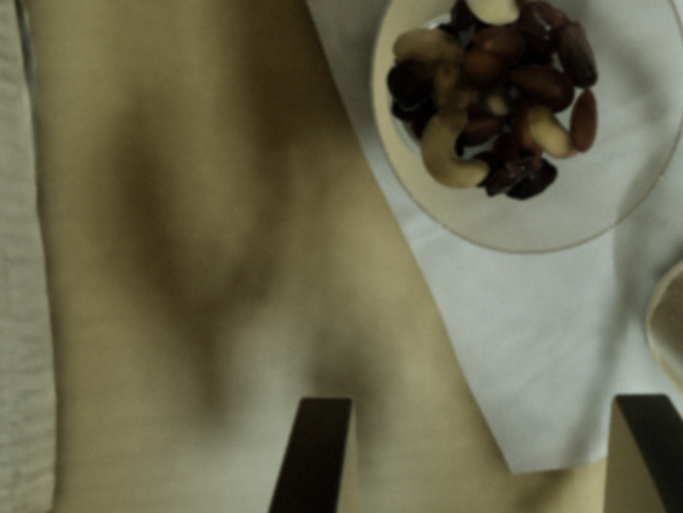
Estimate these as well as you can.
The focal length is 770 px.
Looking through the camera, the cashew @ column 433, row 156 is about 228 millimetres away.
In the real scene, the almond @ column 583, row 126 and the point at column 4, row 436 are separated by 203 millimetres, point to point.
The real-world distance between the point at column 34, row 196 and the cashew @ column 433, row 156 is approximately 122 millimetres.
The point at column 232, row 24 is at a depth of 251 millimetres.
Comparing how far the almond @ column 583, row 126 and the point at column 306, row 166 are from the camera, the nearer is the almond @ column 583, row 126.
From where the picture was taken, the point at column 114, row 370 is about 265 millimetres away.
